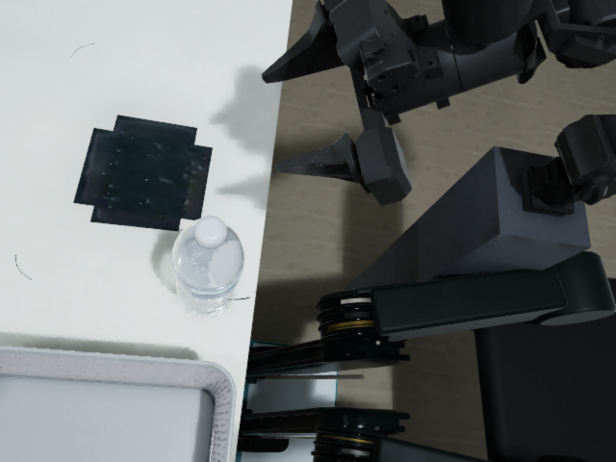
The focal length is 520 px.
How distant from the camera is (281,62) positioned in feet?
1.463

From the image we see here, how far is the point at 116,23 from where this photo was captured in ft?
2.311

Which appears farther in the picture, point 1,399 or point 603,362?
point 603,362

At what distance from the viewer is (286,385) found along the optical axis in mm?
1233

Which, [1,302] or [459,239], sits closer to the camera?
[1,302]

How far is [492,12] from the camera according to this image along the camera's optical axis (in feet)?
1.040

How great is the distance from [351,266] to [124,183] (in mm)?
984

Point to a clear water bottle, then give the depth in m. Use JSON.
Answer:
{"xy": [198, 280], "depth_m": 0.445}

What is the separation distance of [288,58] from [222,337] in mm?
313

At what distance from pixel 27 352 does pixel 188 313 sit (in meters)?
0.184

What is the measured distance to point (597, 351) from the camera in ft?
3.147

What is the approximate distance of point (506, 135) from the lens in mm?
1827

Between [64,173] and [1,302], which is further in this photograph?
[64,173]

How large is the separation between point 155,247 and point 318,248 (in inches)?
37.30

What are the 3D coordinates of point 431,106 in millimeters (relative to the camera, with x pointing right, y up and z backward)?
(433, 437, -1806)

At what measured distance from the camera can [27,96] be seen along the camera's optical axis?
0.640m

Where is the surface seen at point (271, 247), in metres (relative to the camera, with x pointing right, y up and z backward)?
(-0.105, -0.049, -1.500)

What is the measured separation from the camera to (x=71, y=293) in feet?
1.860
